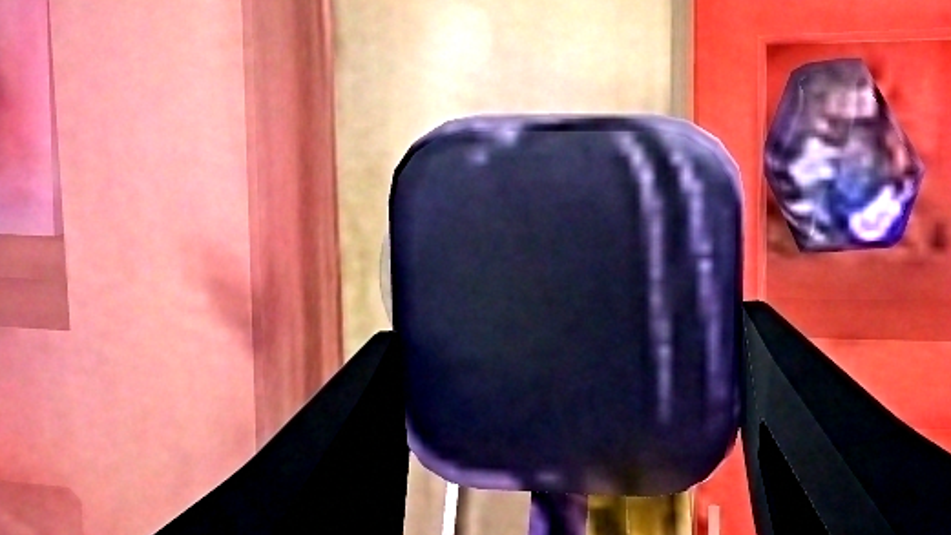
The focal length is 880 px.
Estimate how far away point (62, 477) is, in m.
0.11
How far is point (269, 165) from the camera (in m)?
0.10
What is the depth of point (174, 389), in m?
0.10
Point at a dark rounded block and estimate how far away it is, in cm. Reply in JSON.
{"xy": [581, 369], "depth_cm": 10.8}
